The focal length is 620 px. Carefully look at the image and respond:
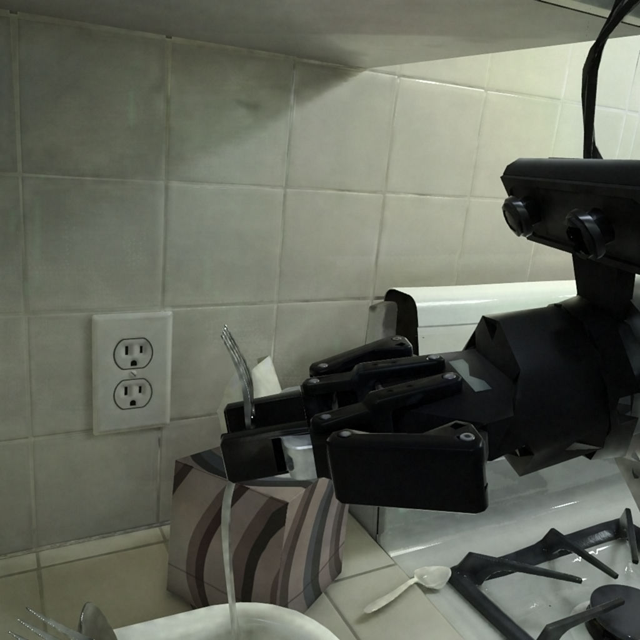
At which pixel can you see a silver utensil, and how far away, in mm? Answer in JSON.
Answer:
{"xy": [228, 577], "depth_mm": 293}

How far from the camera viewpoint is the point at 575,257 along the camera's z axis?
289 millimetres

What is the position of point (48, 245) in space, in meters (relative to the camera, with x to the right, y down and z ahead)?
(-0.216, -0.060, 0.495)

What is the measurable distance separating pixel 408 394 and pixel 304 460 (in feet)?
0.168

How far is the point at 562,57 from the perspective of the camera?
0.679 meters

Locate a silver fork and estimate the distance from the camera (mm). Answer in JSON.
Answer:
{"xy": [68, 633], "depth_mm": 267}

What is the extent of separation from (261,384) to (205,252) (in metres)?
0.142

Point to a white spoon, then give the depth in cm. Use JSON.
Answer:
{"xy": [435, 579], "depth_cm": 59.1}

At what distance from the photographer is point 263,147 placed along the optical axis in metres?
0.553

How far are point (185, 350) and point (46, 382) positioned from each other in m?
0.121

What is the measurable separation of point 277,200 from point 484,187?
0.813 ft

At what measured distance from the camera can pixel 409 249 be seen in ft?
2.162

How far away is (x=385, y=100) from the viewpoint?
1.951 feet

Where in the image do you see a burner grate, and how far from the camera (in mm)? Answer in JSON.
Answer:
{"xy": [539, 553], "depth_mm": 646}

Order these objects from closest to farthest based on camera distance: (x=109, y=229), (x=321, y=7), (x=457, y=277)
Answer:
(x=321, y=7)
(x=109, y=229)
(x=457, y=277)

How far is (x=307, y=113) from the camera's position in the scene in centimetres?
56.2

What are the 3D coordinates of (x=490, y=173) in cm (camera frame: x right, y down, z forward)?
(18.6, -16.0, 67.9)

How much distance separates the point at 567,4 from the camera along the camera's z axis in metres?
0.300

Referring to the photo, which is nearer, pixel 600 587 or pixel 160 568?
pixel 160 568

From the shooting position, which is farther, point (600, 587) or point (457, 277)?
point (457, 277)

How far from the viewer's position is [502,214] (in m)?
0.704
